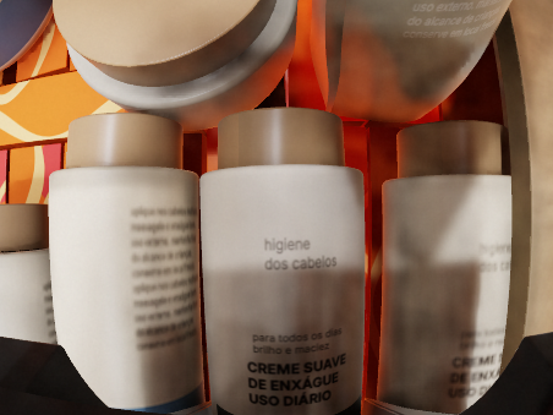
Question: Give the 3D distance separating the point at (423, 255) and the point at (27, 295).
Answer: Roughly 143 mm in a straight line.

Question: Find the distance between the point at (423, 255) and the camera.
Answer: Its depth is about 117 mm.

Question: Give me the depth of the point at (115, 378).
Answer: Close to 109 mm.

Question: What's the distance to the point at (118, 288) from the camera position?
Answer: 111 mm, roughly.

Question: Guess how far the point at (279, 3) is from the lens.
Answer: Estimated at 119 mm.

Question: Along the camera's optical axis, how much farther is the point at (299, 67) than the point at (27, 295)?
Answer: 44 mm behind.

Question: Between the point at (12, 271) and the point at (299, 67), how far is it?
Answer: My estimate is 146 mm.

